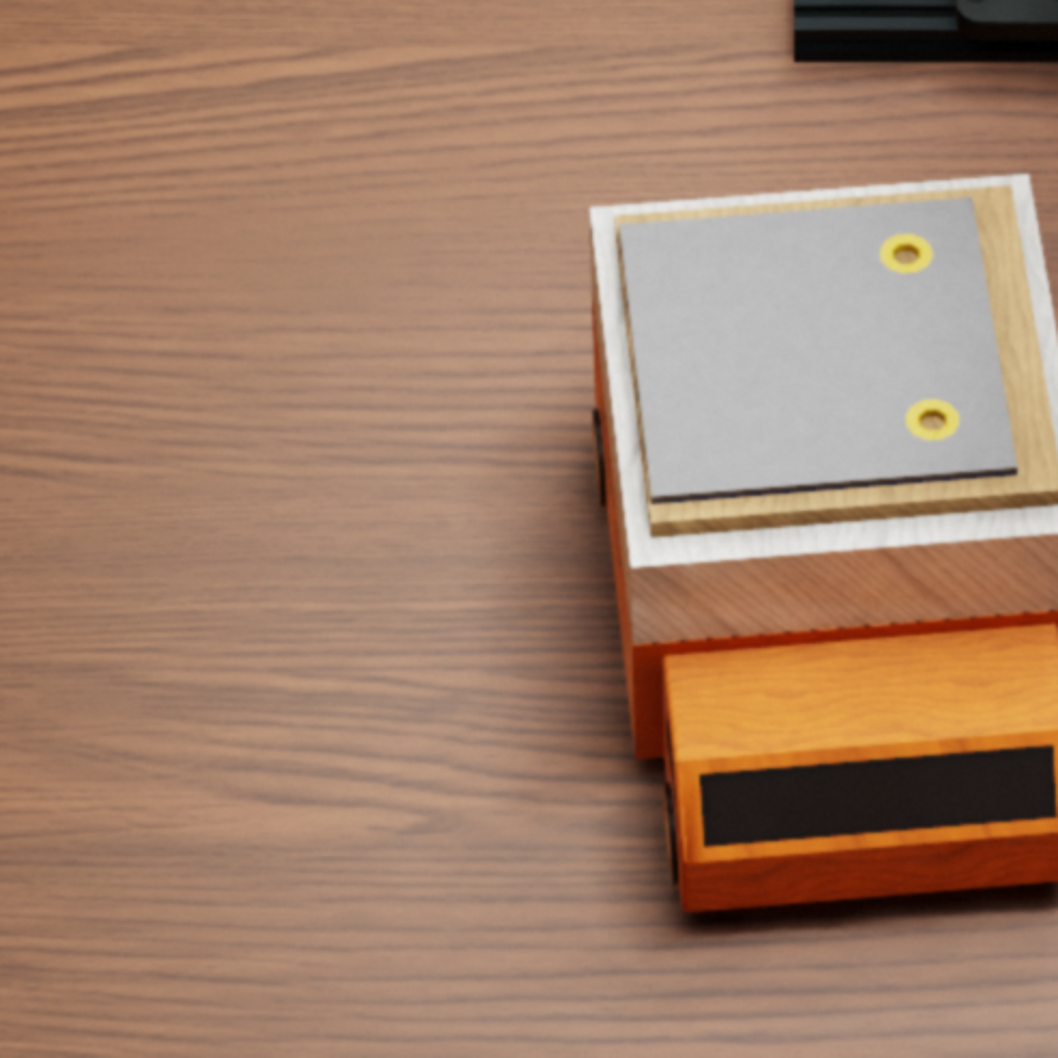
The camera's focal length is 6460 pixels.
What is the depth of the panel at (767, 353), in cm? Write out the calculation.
Physical size ≈ 12.4 cm
Opposite edges: (635, 364), (995, 335)
Size in pixels = √((995 − 635)² + (364 − 335)²) = 361 px
Distance from the camera = focal length × physical size ÷ size in pixels = 6460 × 12.4 ÷ 361 = 221.9 cm
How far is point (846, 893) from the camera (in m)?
2.198
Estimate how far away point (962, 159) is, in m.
2.452
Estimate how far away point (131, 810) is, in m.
2.247
